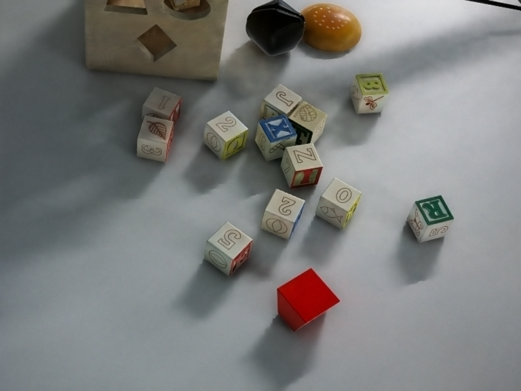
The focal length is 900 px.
Measure the width of the red block located at <296, 311> from the image. Give it in mm. Leave out the unit. 50
How far is the red block located at <296, 311> from me, looking through this camera (mm)? Leave out the unit. 776
How far from the camera would you say the wooden block located at <156, 131> is (mm)? Leave out the unit. 873
